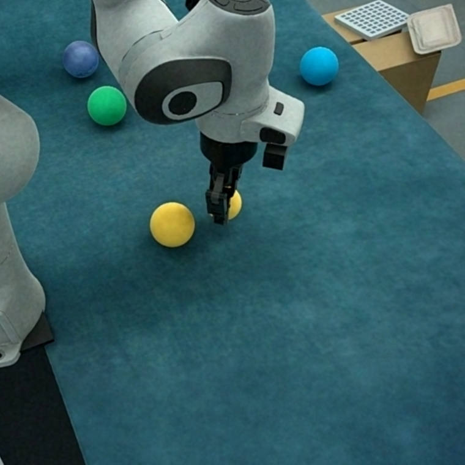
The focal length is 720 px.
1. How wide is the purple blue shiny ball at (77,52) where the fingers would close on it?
0.06 metres
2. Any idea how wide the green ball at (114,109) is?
0.06 metres
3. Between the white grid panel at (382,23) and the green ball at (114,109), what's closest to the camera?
The green ball
